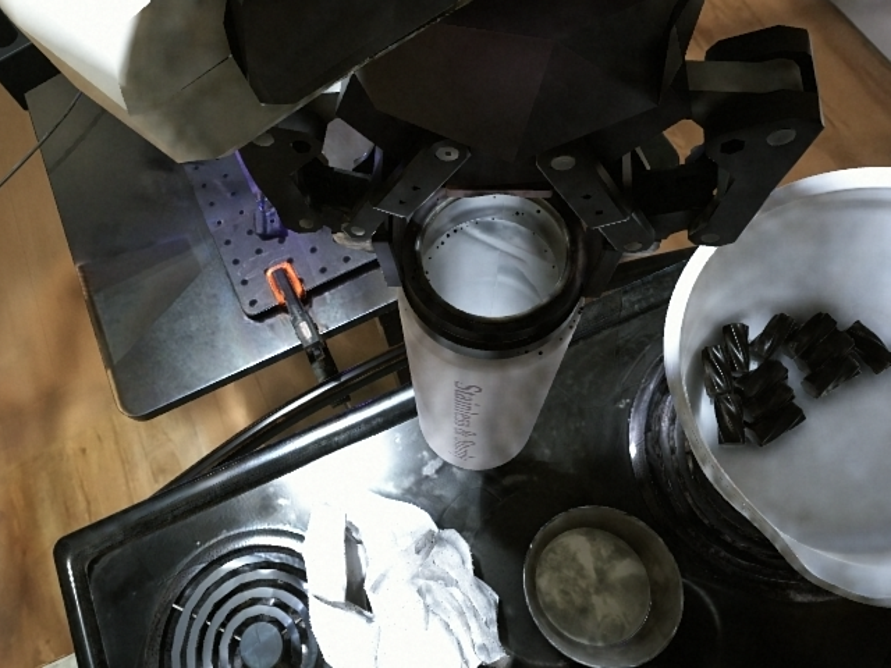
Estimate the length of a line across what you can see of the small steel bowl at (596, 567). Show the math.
Real size ≈ 11.3 cm
Edges: (523, 586), (683, 586)
Size in pixels = 683 − 523 = 160 px
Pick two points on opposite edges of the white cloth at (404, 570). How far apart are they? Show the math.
Real size ≈ 12.6 cm
Edges: (306, 570), (473, 570)
Size in pixels = 473 − 306 = 167 px
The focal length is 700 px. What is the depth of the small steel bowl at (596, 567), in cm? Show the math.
Depth = focal length × real size ÷ size in pixels = 700 × 11.3 ÷ 160 = 49.4 cm
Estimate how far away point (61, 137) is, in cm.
82.0
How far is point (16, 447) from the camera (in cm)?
162.9
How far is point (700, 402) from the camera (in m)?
0.562
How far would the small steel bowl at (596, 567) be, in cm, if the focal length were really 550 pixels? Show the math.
Depth = focal length × real size ÷ size in pixels = 550 × 11.3 ÷ 160 = 38.8 cm
